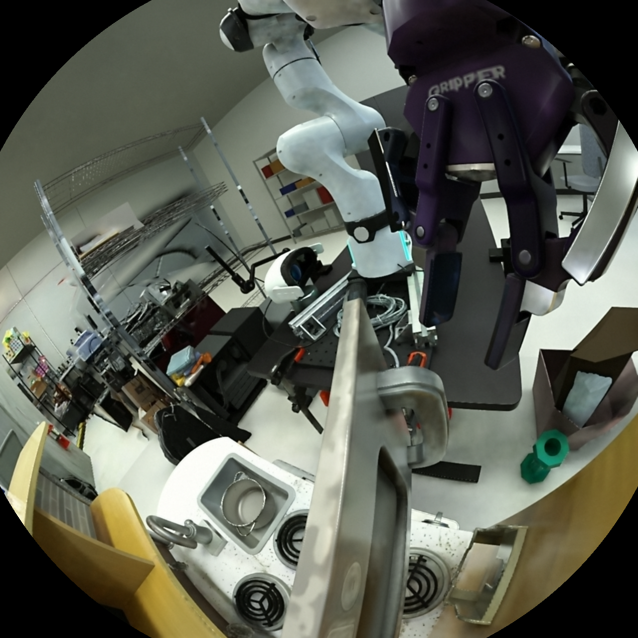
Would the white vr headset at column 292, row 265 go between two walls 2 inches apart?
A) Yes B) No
B) No
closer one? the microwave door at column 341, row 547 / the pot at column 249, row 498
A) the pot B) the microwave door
B) the microwave door
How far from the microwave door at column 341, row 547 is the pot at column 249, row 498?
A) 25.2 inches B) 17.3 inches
A) 25.2 inches
